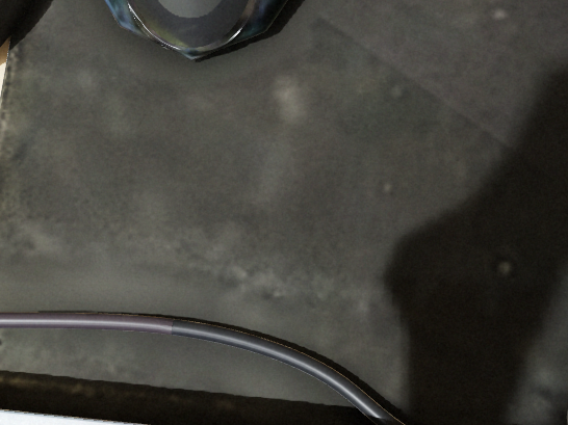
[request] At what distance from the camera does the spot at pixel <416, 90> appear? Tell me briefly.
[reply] Close to 25.8 cm.
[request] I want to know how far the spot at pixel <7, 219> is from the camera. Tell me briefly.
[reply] Estimated at 24.4 cm.
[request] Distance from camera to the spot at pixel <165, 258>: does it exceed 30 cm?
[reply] Nope.
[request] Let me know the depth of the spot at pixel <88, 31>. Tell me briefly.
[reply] The camera is 26.1 cm from the spot at pixel <88, 31>.
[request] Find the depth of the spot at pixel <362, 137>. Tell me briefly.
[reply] Roughly 25.3 cm.
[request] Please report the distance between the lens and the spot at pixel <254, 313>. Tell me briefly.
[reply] Somewhere near 23.8 cm.
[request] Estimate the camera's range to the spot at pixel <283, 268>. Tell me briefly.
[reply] I'd estimate 24.2 cm.
